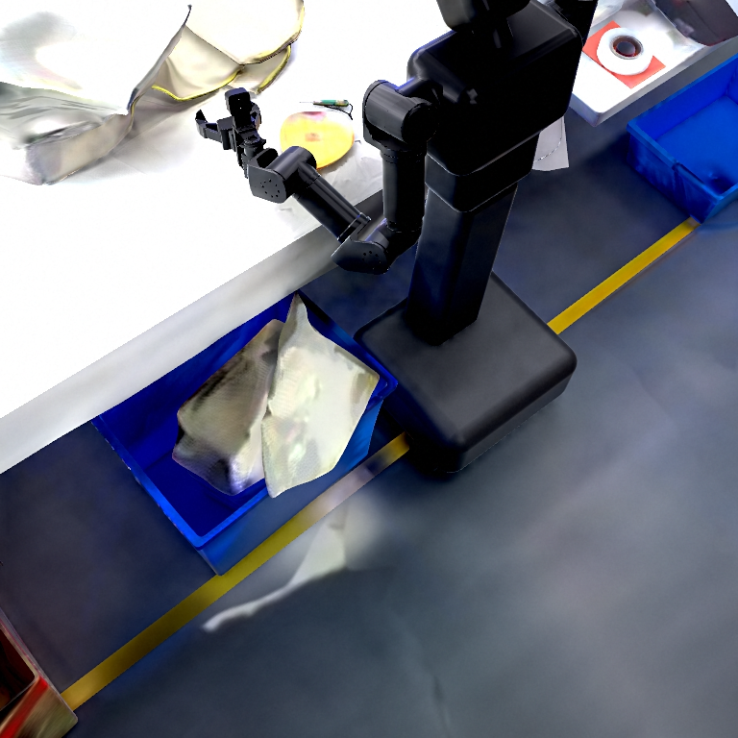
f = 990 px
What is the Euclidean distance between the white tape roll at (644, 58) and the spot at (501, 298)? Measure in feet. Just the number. 2.4
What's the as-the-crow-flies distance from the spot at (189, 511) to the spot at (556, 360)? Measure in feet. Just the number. 3.5
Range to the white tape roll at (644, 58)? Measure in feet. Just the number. 8.5
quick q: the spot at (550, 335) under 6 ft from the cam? Nope.
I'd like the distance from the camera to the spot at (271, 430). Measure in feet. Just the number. 7.4
